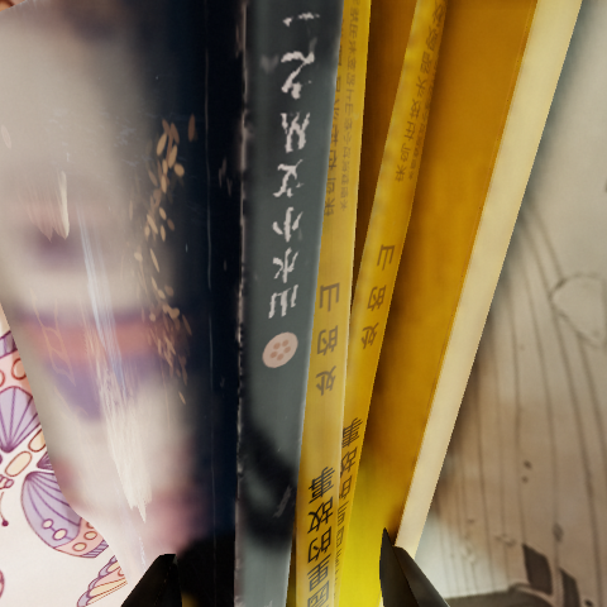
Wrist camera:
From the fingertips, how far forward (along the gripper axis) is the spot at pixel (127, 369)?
1.1 centimetres

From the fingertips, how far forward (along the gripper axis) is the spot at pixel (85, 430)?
6.0 centimetres

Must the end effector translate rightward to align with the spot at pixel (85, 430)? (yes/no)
no

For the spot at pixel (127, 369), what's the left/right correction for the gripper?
3.1 centimetres to the left

